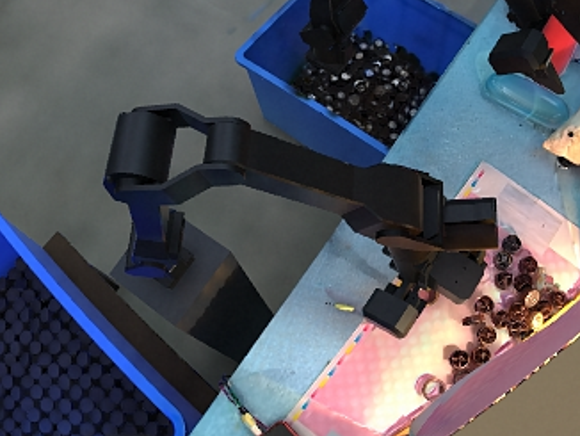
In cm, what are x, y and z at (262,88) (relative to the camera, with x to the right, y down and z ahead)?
(-7.4, -34.0, 148.8)

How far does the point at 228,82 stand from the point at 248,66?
37.6 cm

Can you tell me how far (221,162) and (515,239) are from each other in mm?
521

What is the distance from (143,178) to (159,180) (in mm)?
14

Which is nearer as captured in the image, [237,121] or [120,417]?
[237,121]

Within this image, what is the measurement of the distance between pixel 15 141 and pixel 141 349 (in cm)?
101.9

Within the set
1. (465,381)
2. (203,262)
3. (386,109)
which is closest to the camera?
(465,381)

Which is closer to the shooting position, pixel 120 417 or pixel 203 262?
pixel 203 262

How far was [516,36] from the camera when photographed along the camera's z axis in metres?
0.555

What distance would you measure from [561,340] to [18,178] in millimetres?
1724

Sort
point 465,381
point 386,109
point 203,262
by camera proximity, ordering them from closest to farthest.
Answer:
point 465,381 < point 203,262 < point 386,109

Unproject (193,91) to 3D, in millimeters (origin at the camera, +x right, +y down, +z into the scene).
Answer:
(-304, -392, 1754)

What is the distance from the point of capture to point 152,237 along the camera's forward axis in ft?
2.227

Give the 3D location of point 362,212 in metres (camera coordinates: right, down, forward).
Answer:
(0.067, -0.005, 0.537)

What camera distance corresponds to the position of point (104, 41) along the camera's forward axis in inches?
73.60

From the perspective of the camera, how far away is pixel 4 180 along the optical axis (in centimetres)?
172.0

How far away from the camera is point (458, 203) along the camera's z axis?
0.596 meters

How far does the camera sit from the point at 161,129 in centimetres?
49.5

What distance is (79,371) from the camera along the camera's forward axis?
111.0cm

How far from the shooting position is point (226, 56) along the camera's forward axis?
5.871ft

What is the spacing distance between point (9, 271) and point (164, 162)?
2.928 ft

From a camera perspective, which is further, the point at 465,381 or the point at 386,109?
the point at 386,109

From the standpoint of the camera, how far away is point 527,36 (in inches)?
21.26
